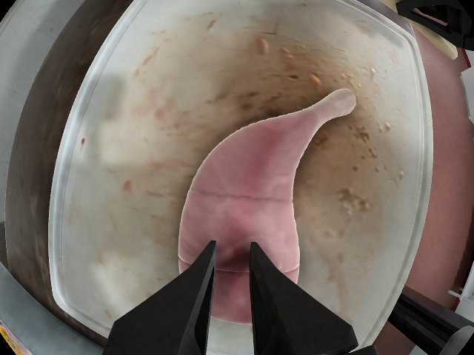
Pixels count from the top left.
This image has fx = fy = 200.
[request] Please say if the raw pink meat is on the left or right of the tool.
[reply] right
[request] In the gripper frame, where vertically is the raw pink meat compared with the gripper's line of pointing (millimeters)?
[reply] up by 44 mm
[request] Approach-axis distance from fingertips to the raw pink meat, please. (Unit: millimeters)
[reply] 24 mm
